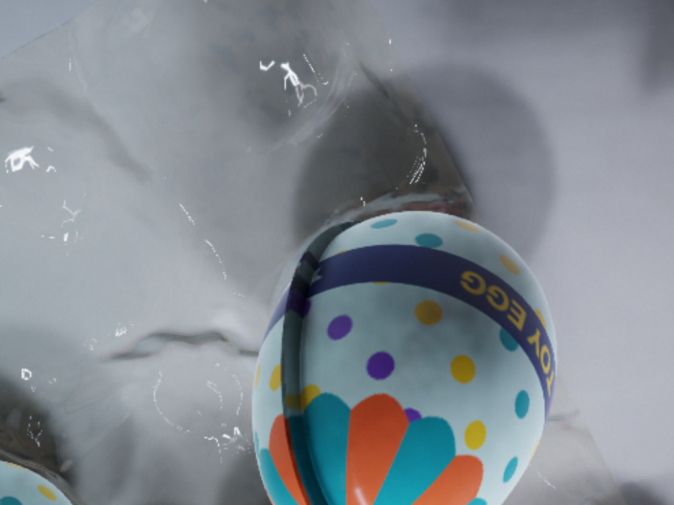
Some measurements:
Tell which is farther away: pixel (666, 380) or the toy egg at (357, 433).
pixel (666, 380)
Judge whether pixel (484, 6) lies more than 2.7 inches away from the camera. (Y/N)
Y
Q: distance between the toy egg at (357, 433) and pixel (666, 380)?
4.2 inches
